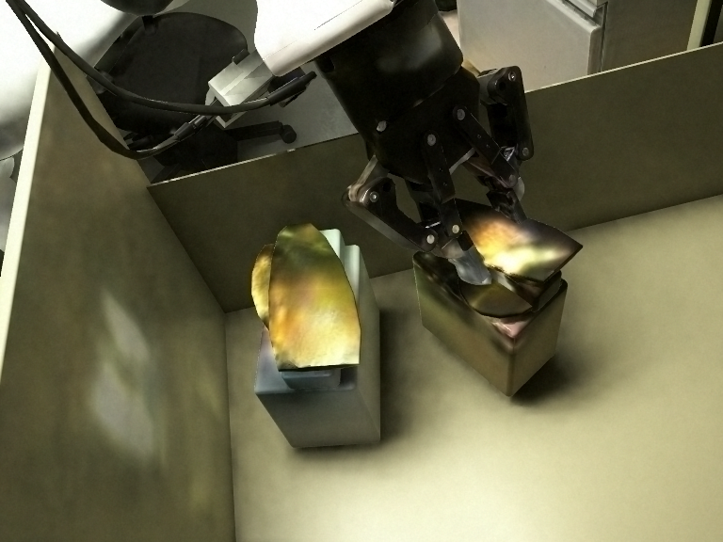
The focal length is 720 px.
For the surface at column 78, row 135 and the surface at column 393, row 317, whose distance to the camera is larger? The surface at column 393, row 317
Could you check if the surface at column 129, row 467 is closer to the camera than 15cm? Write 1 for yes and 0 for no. 0
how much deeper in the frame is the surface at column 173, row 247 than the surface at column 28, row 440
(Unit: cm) ~25.8cm
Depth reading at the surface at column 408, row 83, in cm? ~38.4cm
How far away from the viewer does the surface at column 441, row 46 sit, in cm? ~38.6cm
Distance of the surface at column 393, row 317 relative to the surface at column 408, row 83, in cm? ~27.2cm
